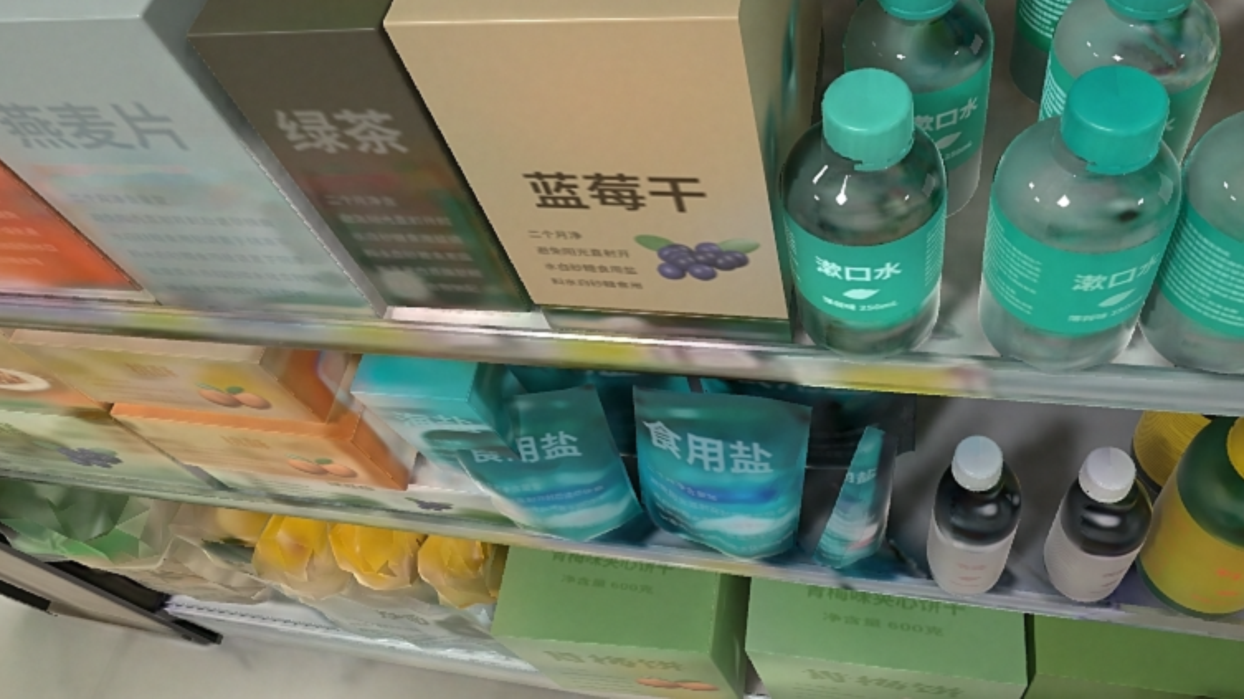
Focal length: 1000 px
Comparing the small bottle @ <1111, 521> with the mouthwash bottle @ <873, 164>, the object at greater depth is the small bottle.
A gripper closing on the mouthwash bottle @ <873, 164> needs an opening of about 0.06 m.
